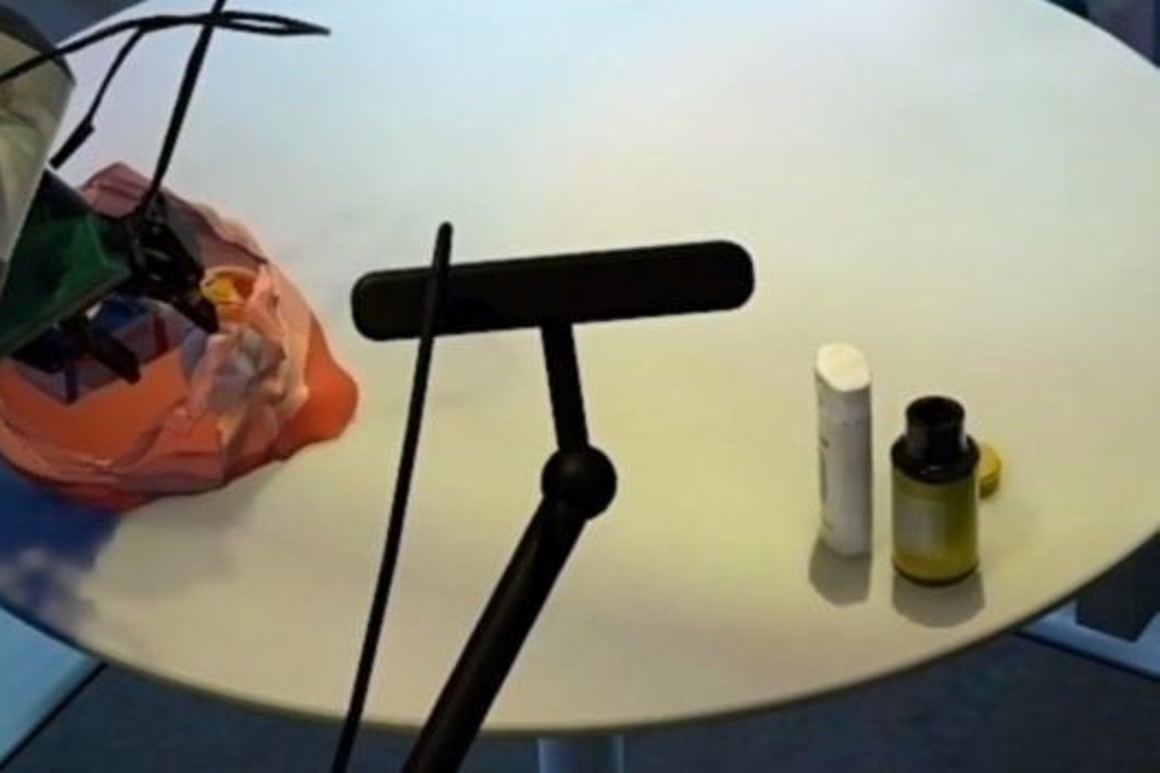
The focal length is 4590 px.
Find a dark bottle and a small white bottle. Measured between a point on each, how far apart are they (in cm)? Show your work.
Dark bottle: at (932, 514), depth ≈ 255.9 cm
Small white bottle: at (844, 448), depth ≈ 257.8 cm
Offset in the image plane ≈ 5.9 cm
Depth offset = 257.8 - 255.9 = 1.9 cm
Straight-line distance = sqrt(offset in the image plane^2 + depth offset^2) = sqrt(5.9^2 + 1.9^2) = 6.2 cm
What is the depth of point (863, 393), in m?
2.560
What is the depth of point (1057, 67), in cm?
306.1
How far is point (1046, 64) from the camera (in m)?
3.064
